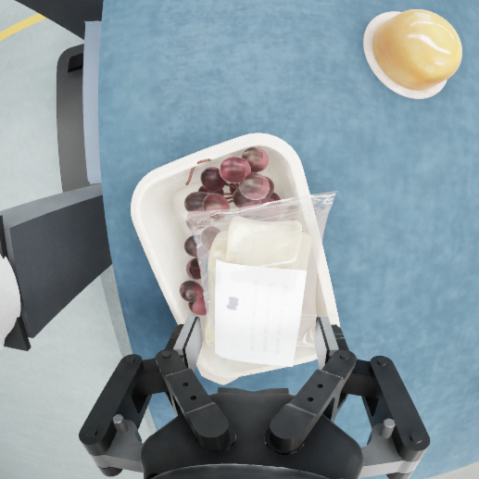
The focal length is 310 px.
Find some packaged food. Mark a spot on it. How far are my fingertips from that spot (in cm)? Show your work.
Where the fingertips would meet: at (257, 327), depth ~ 19.2 cm
Packaged food: at (249, 245), depth ~ 17.6 cm
Ahead = object depth - fingertip depth = 17.6 - 19.2 = -1.6 cm
Right of the fingertips ~ -0.4 cm
Down from the fingertips ~ -5.0 cm
Straight-line distance = sqrt(ahead**2 + right**2 + down**2) = sqrt((-1.6)**2 + (-0.4)**2 + (-5.0)**2) = 5.3 cm
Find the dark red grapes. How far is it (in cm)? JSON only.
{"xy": [238, 169], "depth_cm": 17.3}
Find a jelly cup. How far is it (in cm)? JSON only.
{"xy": [426, 56], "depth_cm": 16.6}
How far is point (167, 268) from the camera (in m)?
0.224
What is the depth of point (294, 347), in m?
0.208
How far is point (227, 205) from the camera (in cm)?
19.4
